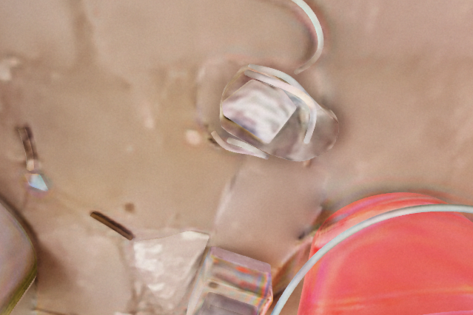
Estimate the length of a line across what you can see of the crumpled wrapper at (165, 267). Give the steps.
True size ≈ 5.2 cm
Opposite edges: (134, 256), (193, 277)
Size in the image = √((193 − 134)² + (277 − 256)²) = 63 px
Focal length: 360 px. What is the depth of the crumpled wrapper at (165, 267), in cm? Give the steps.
Depth = focal length × true size / size in the image = 360 × 5.2 / 63 = 29.7 cm
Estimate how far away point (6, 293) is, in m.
0.270
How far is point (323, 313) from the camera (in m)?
0.183
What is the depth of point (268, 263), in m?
0.294
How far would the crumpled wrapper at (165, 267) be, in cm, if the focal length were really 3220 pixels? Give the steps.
Depth = focal length × true size / size in the image = 3220 × 5.2 / 63 = 265.8 cm
